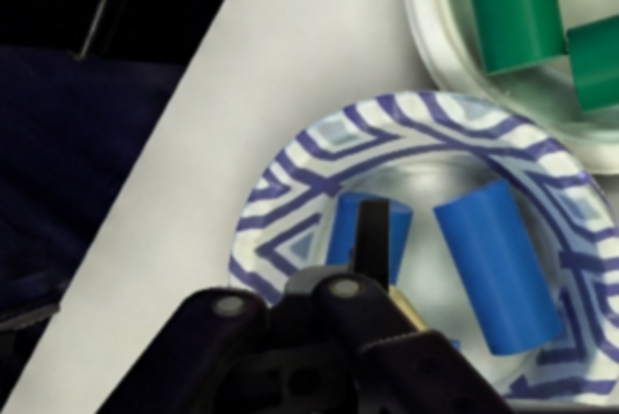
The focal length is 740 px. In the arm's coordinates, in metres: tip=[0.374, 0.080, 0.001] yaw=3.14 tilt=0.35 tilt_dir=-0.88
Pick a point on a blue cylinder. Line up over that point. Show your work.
Blue cylinder: at (489, 210)
Where the gripper would land: (537, 185)
Error right in the picture ~ -0.016 m
Error up in the picture ~ -0.008 m
Picture right, in the arm's axes = (cos(yaw), sin(yaw)) = (cos(3.14), sin(3.14)) = (-1.000, 0.002)
Picture up, in the arm's axes = (-sin(yaw), cos(yaw)) = (-0.002, -1.000)
Move = error right * picture right + error up * picture up = -0.016 * (-1.000, 0.002) + (-0.008) * (-0.002, -1.000) = (0.016, 0.008) m
Target = tip + move = (0.374, 0.080) + (0.016, 0.008) = (0.390, 0.088) m
Distance to move = sqrt(0.016**2 + 0.008**2) = 0.018 m
Already lined up (within 0.02 m)? 0.018 < 0.02, so yes
